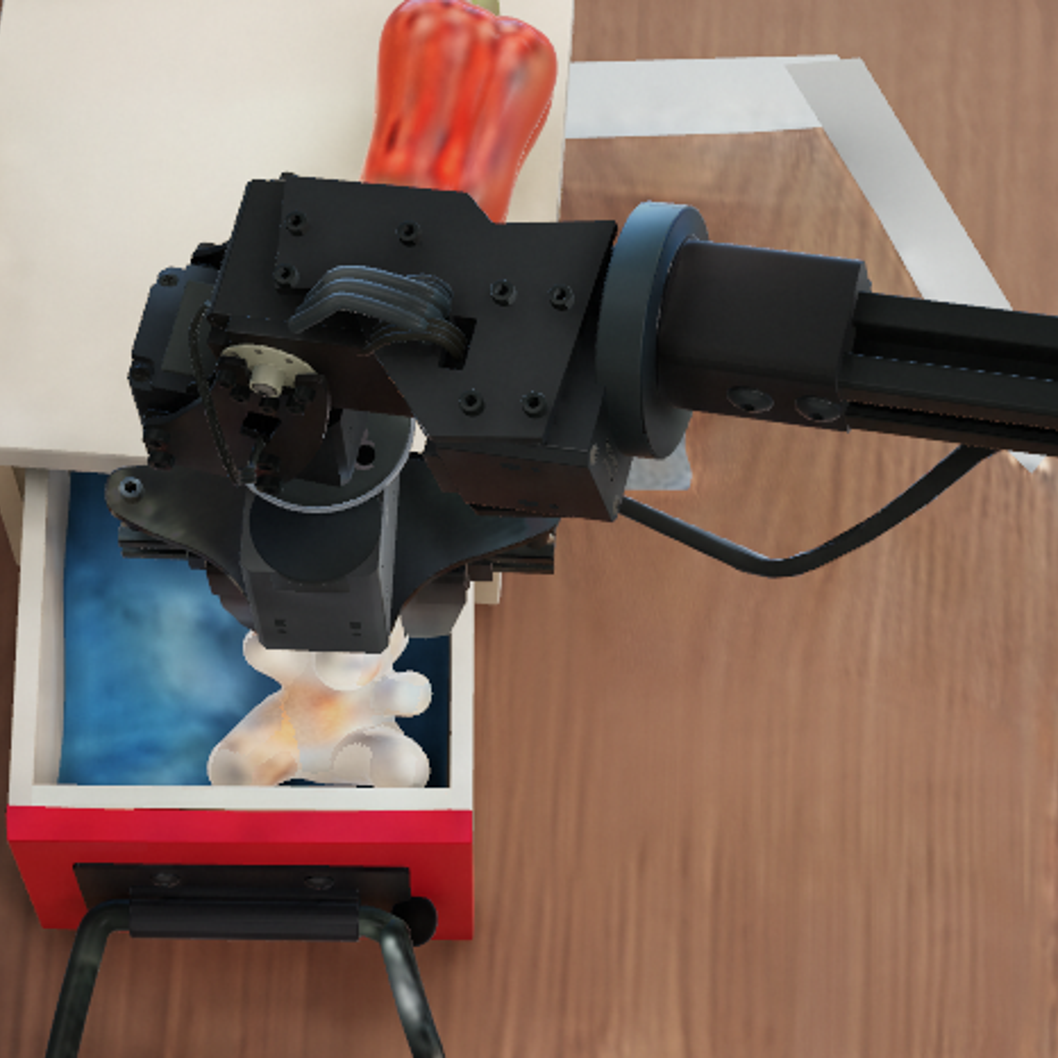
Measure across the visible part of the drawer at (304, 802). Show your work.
Physical size ≈ 11.4 cm
Endpoints: (9, 802), (471, 802)
Apparent size = 471 - 9 = 462 px
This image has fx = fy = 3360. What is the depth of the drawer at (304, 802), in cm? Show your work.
Distance = focal length · physical size / apparent size = 3360 · 11.4 / 462 = 82.9 cm
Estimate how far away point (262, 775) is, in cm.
85.1
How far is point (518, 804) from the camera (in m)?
0.918
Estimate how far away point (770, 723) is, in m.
0.925
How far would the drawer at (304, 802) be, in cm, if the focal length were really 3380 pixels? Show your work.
Distance = focal length · physical size / apparent size = 3380 · 11.4 / 462 = 83.4 cm
